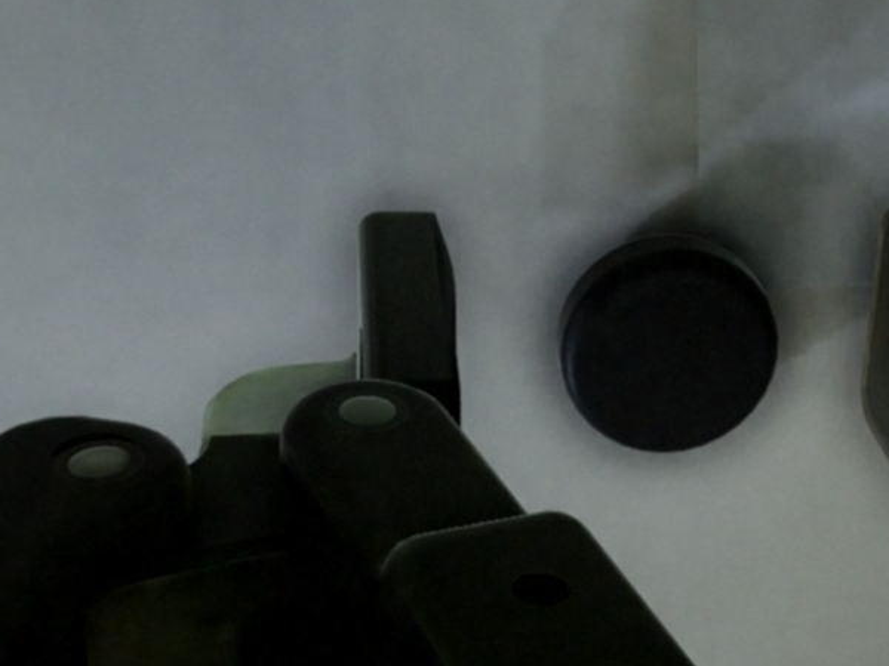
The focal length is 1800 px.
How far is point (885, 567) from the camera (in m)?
0.195
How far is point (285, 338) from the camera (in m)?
0.182
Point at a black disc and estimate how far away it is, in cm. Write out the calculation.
Position in the image: (666, 326)
Edges: (567, 393), (765, 294)
Size in pixels = √((765 − 567)² + (393 − 294)²) = 221 px
Physical size ≈ 2.1 cm
Depth = focal length × physical size / size in pixels = 1800 × 2.1 / 221 = 17.1 cm
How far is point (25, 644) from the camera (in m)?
0.101
